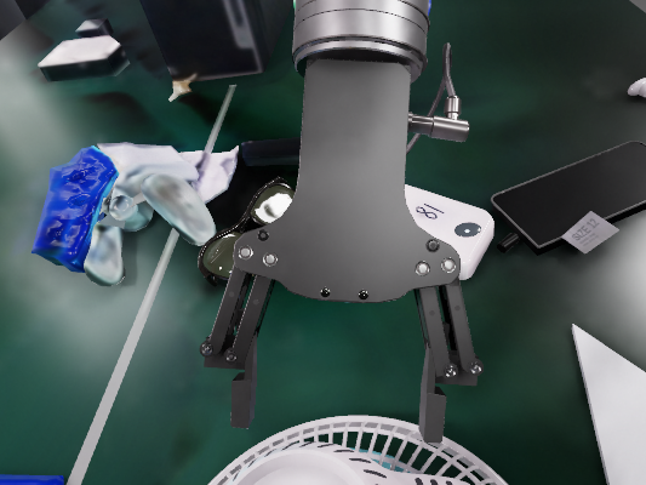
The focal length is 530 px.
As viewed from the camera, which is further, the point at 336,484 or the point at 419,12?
the point at 419,12

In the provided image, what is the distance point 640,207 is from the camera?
0.44 metres

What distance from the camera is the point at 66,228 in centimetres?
53.5

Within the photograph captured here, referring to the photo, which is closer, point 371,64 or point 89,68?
point 371,64

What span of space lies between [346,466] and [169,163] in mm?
483

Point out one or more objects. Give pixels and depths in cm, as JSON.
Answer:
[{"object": "small box", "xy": [86, 60], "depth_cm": 86.9}, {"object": "black phone", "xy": [628, 169], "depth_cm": 46.5}, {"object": "white desk fan", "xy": [330, 467], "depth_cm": 19.0}]

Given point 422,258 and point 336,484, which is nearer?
point 336,484

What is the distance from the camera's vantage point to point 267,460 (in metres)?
0.19

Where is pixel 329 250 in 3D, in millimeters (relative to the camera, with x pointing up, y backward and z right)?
(-3, -209, 2)

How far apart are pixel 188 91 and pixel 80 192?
0.27m

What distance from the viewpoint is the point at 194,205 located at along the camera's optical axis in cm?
55.2

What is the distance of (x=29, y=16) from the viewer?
48.76 inches

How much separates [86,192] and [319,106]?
43.5 cm

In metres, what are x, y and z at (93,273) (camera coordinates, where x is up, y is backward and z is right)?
(-0.029, -0.492, -0.212)

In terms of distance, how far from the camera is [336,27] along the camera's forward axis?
0.660 feet

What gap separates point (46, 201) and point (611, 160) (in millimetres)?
578

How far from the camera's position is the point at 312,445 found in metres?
0.20

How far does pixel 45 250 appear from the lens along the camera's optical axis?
51.8 centimetres
